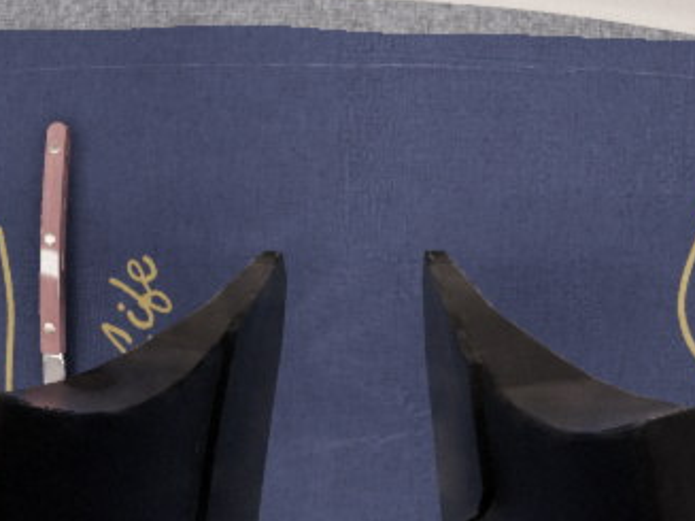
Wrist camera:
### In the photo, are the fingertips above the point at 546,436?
yes

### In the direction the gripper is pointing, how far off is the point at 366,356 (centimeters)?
approximately 3.6 cm

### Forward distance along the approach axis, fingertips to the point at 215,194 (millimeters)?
approximately 99 mm

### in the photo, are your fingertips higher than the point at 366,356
yes

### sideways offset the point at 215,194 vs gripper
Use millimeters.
73 mm left

